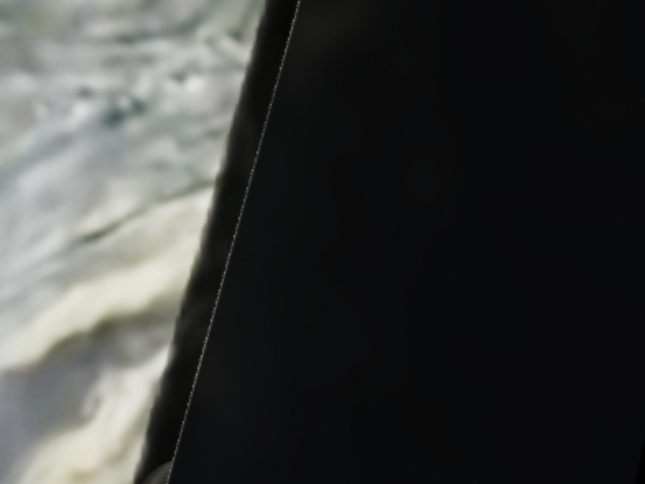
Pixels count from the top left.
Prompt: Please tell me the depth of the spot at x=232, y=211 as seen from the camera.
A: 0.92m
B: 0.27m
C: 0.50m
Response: B

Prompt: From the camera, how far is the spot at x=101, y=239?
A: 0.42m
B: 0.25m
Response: B

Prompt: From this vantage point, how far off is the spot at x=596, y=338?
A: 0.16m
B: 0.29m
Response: A

